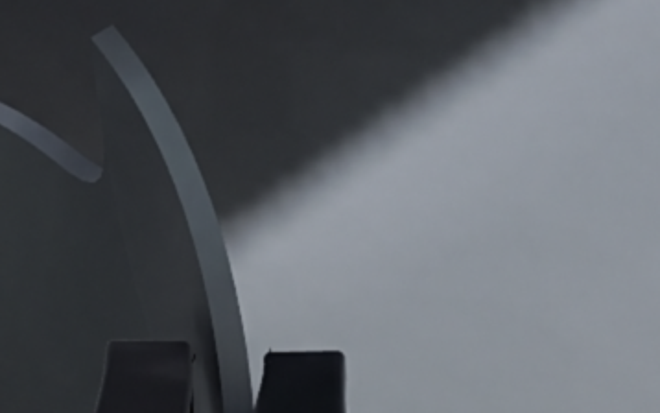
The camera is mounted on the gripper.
<question>When you look at this picture and think about how far things are from the camera, which would you say is nearer, the spot at 52,393 or the spot at 496,201?</question>
<answer>The spot at 52,393</answer>
<question>How far away from the viewer does the spot at 255,247 sit, in centimeters? A rough figure will do.</question>
<answer>Roughly 41 centimetres</answer>
<question>Quick one: depth of the spot at 535,198, in centimeters? A rough figure will do.</question>
<answer>Roughly 40 centimetres</answer>
<question>dist the spot at 535,198 to the spot at 122,408, in centimeters? A rough figure will do.</question>
<answer>Roughly 30 centimetres</answer>
<question>How far into the scene is the spot at 412,401, counting from the camera, in centimeters? A rough figure will do.</question>
<answer>Roughly 38 centimetres</answer>
<question>Is the spot at 122,408 farther from the camera than the spot at 388,139?</question>
<answer>No</answer>
<question>I'm wondering how far the spot at 496,201 is from the spot at 255,247. Give it in centimeters. A rough figure will do.</question>
<answer>Roughly 6 centimetres</answer>
<question>dist the spot at 412,401 to the spot at 52,393, in centimeters? A rough figure will do.</question>
<answer>Roughly 17 centimetres</answer>
